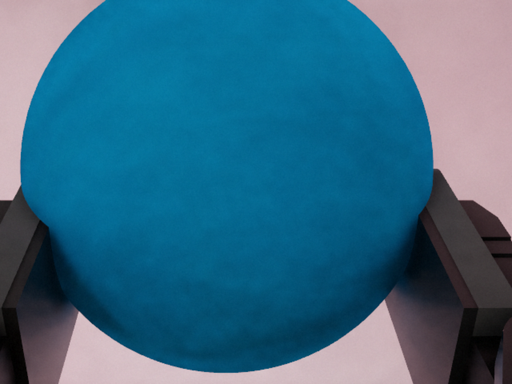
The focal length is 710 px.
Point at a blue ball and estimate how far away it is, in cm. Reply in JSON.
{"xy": [257, 149], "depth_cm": 8.1}
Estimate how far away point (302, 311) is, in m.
0.088
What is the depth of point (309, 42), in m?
0.086
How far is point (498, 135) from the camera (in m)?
0.220
